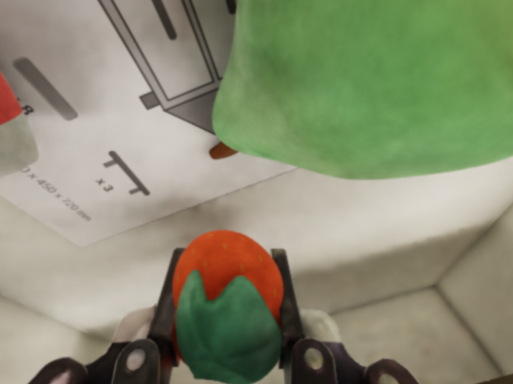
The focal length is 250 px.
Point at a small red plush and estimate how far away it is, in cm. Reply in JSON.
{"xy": [220, 336], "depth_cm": 7.4}
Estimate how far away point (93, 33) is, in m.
0.071
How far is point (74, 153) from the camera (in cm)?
9.5
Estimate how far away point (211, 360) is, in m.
0.074
